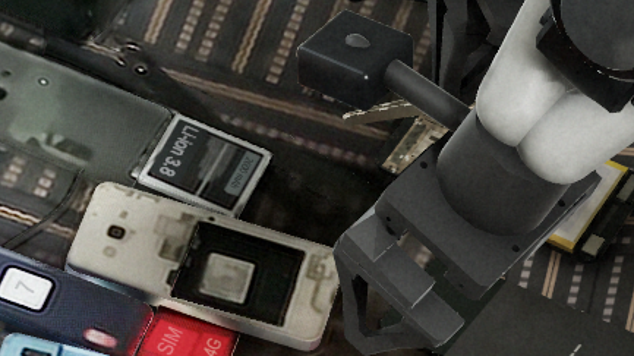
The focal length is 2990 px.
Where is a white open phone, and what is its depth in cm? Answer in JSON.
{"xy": [249, 274], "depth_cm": 163.6}
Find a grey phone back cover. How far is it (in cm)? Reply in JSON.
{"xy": [47, 100], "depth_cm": 171.1}
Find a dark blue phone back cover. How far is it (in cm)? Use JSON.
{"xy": [103, 314], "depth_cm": 160.0}
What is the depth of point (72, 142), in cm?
169.1
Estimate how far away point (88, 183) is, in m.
1.677
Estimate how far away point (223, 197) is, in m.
1.674
